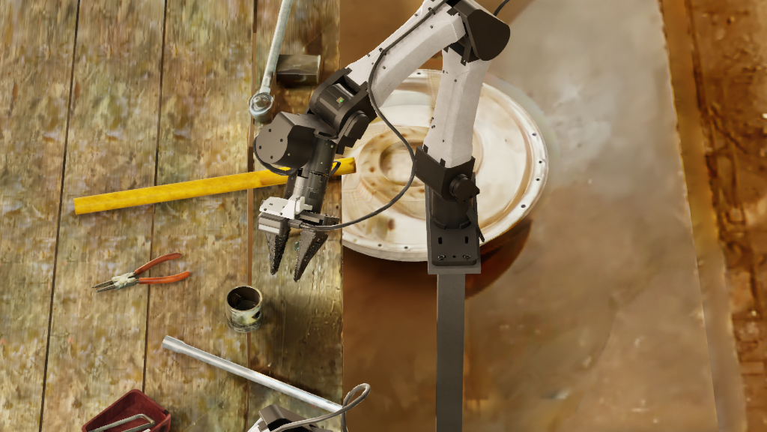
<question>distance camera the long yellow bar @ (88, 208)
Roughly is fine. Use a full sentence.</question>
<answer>The distance between the camera and the long yellow bar @ (88, 208) comes out to 4.5m.</answer>
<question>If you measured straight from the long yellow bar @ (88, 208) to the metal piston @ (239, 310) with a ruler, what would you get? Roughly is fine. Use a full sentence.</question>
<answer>distance from the long yellow bar @ (88, 208) to the metal piston @ (239, 310) is roughly 0.3m</answer>
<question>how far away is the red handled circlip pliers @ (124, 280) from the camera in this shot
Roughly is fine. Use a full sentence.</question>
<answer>In camera coordinates, the red handled circlip pliers @ (124, 280) have a depth of 4.4m.</answer>
